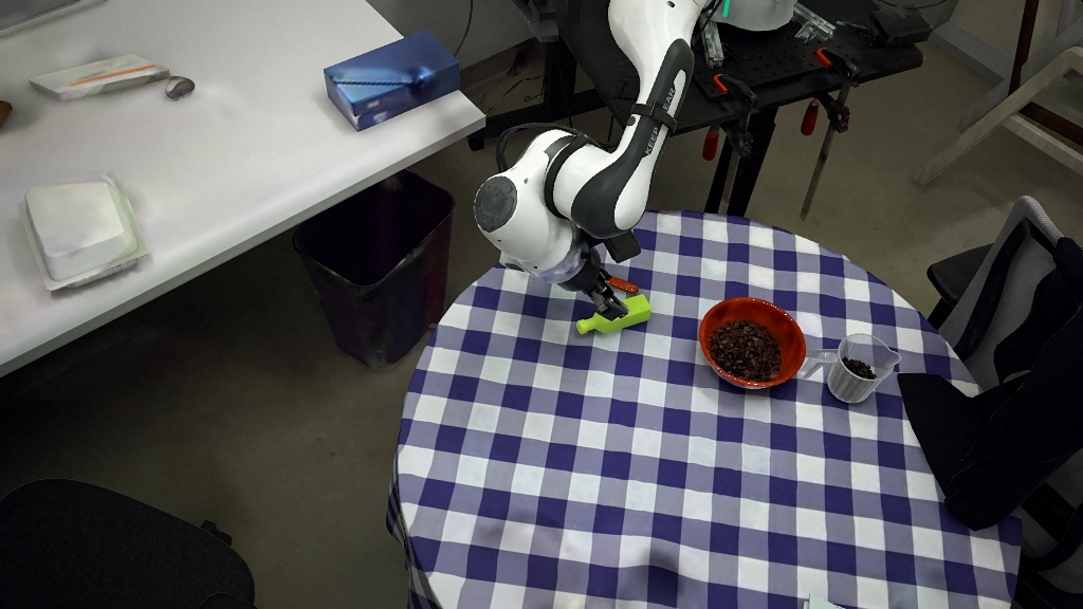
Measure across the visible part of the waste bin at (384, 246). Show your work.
Real size ≈ 33.8 cm
Opposite edges: (321, 308), (451, 240)
Apparent size = √((451 - 321)² + (308 - 240)²) = 147 px
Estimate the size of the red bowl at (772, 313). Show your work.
Real size ≈ 16.4 cm
Opposite edges: (700, 343), (805, 343)
Apparent size = 805 - 700 = 105 px
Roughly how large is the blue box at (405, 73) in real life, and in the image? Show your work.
Real size ≈ 24.1 cm
Opposite edges: (333, 103), (452, 55)
Apparent size = √((452 - 333)² + (103 - 55)²) = 128 px
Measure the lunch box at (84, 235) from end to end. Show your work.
Real size ≈ 17.5 cm
Opposite edges: (63, 179), (100, 277)
Apparent size = √((100 - 63)² + (277 - 179)²) = 105 px
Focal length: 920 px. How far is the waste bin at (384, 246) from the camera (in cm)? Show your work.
Depth = focal length · real size / apparent size = 920 · 33.8 / 147 = 211.5 cm
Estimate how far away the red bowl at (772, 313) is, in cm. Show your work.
Depth = focal length · real size / apparent size = 920 · 16.4 / 105 = 143.7 cm
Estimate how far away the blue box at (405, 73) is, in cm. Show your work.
Depth = focal length · real size / apparent size = 920 · 24.1 / 128 = 173.2 cm
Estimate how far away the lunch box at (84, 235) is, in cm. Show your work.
Depth = focal length · real size / apparent size = 920 · 17.5 / 105 = 153.3 cm
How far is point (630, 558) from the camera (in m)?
1.256
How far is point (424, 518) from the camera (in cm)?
127.6
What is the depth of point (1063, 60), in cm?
219.7
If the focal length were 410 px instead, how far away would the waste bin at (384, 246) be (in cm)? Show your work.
Depth = focal length · real size / apparent size = 410 · 33.8 / 147 = 94.3 cm
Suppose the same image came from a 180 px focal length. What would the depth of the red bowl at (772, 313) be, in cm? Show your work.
Depth = focal length · real size / apparent size = 180 · 16.4 / 105 = 28.1 cm
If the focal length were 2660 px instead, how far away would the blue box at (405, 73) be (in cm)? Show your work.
Depth = focal length · real size / apparent size = 2660 · 24.1 / 128 = 500.8 cm
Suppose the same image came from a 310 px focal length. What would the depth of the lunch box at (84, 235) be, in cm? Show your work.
Depth = focal length · real size / apparent size = 310 · 17.5 / 105 = 51.7 cm
